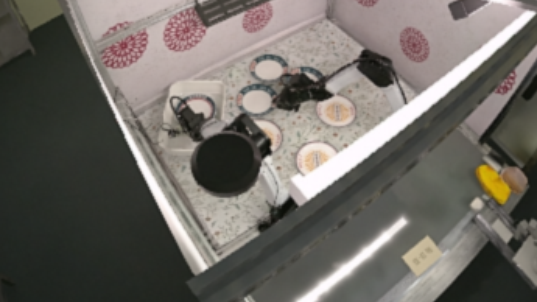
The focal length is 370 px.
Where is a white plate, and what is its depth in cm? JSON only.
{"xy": [259, 95], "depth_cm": 158.5}
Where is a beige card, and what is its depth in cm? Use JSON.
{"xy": [427, 259], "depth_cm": 115.3}
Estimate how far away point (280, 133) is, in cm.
145.8
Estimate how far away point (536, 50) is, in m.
1.020
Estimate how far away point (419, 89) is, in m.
1.640
